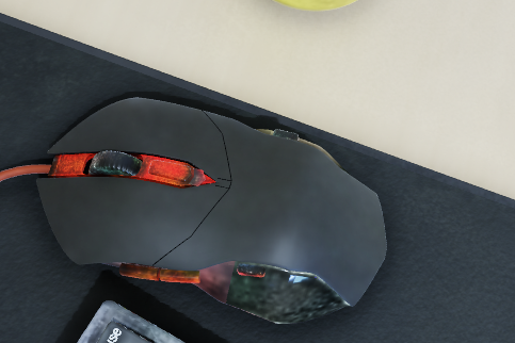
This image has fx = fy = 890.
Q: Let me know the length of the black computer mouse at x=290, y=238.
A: approx. 0.119m
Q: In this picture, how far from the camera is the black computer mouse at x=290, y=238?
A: approx. 0.281m
